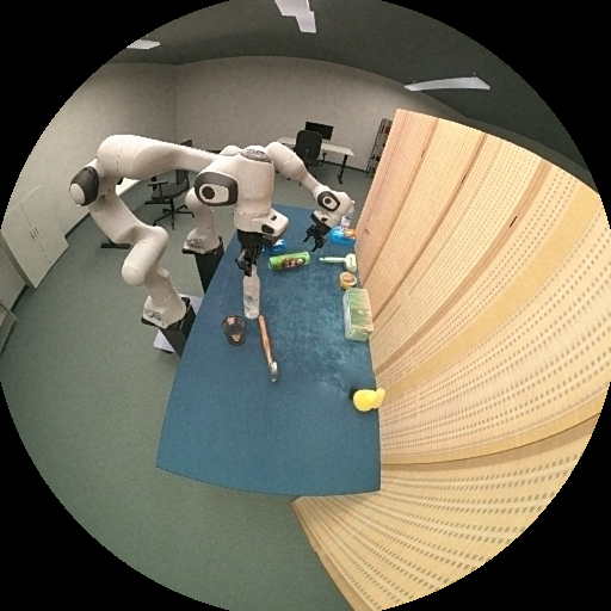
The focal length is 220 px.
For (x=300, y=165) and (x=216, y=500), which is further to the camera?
(x=216, y=500)

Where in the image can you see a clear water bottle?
(251,307)

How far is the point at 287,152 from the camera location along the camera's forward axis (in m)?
0.750

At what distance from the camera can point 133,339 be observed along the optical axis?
1.417 m

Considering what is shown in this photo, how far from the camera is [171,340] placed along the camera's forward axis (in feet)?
3.079

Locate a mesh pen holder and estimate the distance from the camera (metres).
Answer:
(233, 323), 0.850 metres

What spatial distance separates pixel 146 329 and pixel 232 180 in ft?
5.647

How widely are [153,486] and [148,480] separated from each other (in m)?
0.052

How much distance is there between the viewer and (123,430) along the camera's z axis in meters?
0.976

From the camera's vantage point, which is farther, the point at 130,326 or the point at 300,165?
the point at 130,326

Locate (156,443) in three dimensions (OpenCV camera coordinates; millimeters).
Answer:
(-1004, 932, 1011)

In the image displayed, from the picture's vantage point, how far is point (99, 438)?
2.810 feet

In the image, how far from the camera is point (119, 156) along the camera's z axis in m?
0.273

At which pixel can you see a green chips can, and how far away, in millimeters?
(295, 261), 1130 millimeters

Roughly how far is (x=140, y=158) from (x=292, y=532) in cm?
185.1

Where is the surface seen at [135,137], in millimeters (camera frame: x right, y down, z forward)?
(-394, -389, 281)

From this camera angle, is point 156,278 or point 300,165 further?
point 300,165

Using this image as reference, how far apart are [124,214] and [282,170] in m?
0.644

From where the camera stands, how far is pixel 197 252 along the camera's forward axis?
1.106 meters

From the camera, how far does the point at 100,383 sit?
43.66 inches
